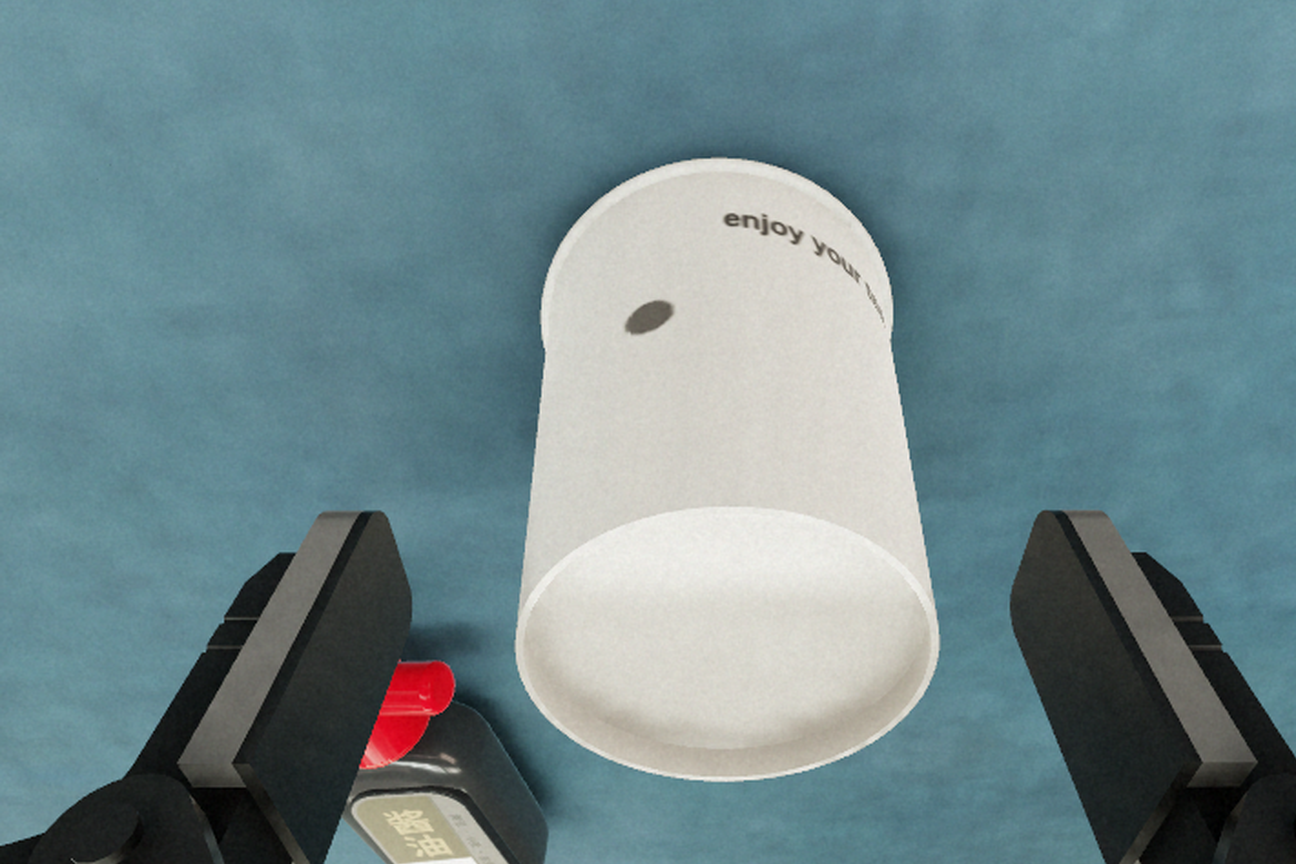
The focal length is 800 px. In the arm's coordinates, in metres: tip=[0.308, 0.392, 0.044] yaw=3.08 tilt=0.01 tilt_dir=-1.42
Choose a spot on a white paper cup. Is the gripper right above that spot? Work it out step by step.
White paper cup: pixel (702, 361)
Spot straight below the gripper: (707, 307)
Offset right in the image ≈ -0.001 m
Offset up in the image ≈ 0.023 m (measured parallel to the ground, though from here the point appears below the landing spot)
Image right, in the arm's axes = (cos(yaw), sin(yaw)) = (cos(3.08), sin(3.08)) = (-0.998, 0.062)
Image up, in the arm's axes = (-sin(yaw), cos(yaw)) = (-0.062, -0.998)
Move = offset right × image right + offset up × image up = -0.001 × (-0.998, 0.062) + 0.023 × (-0.062, -0.998) = (0.000, -0.023) m
Goal = tip + move = (0.308, 0.392) + (0.000, -0.023) = (0.308, 0.369) m
Distance to move = √(0.000² + (-0.023)²) = 0.023 m
Lined up (within 0.02 m)? 0.023 ≥ 0.02, so no
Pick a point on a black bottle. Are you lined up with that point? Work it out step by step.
Black bottle: pixel (452, 830)
Spot straight below the gripper: (707, 307)
Offset right in the image ≈ -0.075 m
Offset up in the image ≈ -0.156 m
Image right, in the arm's axes = (cos(yaw), sin(yaw)) = (cos(3.08), sin(3.08)) = (-0.998, 0.062)
Image up, in the arm's axes = (-sin(yaw), cos(yaw)) = (-0.062, -0.998)
Move = offset right × image right + offset up × image up = -0.075 × (-0.998, 0.062) + (-0.156) × (-0.062, -0.998) = (0.085, 0.151) m
Goal = tip + move = (0.308, 0.392) + (0.085, 0.151) = (0.393, 0.543) m
Distance to move = √(0.085² + 0.151²) = 0.173 m
Lined up (within 0.02 m)? 0.173 ≥ 0.02, so no
